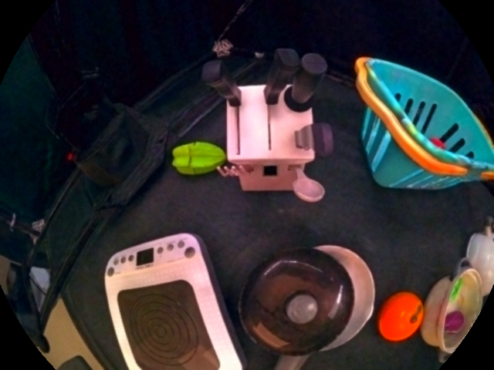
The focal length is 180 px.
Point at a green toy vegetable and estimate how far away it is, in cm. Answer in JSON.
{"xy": [206, 155], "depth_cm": 24.2}
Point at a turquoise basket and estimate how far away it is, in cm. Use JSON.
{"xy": [387, 156], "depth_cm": 16.9}
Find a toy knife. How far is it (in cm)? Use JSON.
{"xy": [221, 81], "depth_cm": 8.7}
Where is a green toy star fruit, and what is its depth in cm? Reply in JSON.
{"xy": [178, 154], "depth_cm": 24.0}
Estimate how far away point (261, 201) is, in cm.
23.4
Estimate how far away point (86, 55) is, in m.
0.211
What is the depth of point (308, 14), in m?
0.257
